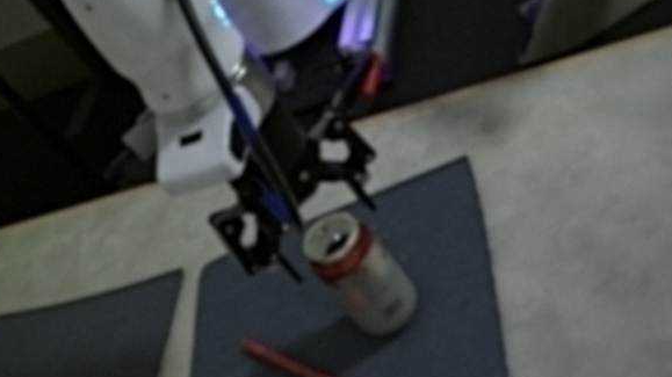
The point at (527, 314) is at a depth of 0.908 metres.
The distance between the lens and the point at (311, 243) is 0.924 metres.
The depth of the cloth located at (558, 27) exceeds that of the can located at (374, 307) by 0.220 metres.
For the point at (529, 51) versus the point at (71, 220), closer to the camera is the point at (529, 51).
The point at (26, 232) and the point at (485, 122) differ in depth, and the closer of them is the point at (485, 122).
